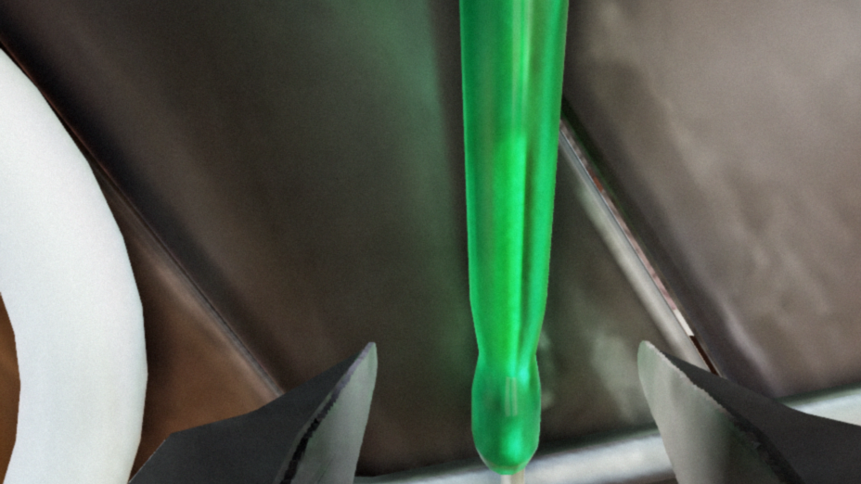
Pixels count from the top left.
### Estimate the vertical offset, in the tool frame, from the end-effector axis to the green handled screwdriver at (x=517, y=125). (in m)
up by 0.032

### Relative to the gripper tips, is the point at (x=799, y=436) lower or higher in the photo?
lower

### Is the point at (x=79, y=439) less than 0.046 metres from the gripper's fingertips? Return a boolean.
false

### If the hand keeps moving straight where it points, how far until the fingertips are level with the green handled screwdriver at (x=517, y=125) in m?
0.010

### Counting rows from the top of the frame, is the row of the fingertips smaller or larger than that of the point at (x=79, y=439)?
smaller

